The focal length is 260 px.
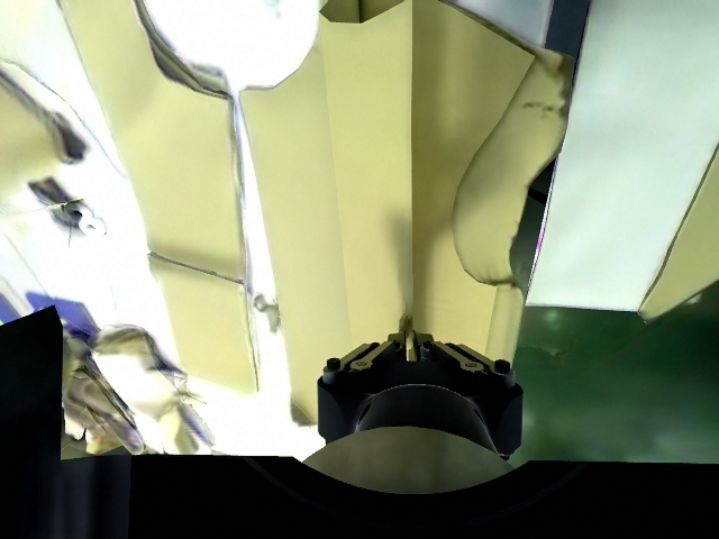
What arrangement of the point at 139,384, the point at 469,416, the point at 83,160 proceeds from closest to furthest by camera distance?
the point at 469,416, the point at 83,160, the point at 139,384

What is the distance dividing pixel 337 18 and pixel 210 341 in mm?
586

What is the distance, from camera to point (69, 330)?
29.33 inches

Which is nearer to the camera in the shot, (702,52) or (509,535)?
(509,535)

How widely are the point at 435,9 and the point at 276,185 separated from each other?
25.2 cm

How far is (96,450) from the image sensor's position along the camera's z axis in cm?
82.2

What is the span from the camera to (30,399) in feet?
0.042

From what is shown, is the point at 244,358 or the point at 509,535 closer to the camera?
the point at 509,535

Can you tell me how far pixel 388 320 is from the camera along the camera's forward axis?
0.246 m

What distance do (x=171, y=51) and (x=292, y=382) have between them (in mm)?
552

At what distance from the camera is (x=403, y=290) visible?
214 mm

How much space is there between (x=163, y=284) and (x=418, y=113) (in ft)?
1.793

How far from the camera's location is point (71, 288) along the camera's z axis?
65.9 centimetres

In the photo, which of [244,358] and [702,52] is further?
[244,358]

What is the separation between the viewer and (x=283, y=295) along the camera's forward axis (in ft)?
1.474

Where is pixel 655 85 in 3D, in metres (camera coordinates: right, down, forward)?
(0.325, -0.198, 0.251)

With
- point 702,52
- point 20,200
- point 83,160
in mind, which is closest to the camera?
point 702,52

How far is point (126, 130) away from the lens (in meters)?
0.394

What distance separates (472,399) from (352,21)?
30.6 centimetres

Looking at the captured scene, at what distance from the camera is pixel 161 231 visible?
464mm

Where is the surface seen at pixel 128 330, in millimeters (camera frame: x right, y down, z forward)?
(-514, 142, 645)

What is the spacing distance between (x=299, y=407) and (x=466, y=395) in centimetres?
57.2

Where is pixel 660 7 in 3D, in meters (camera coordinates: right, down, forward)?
(0.294, -0.253, 0.224)
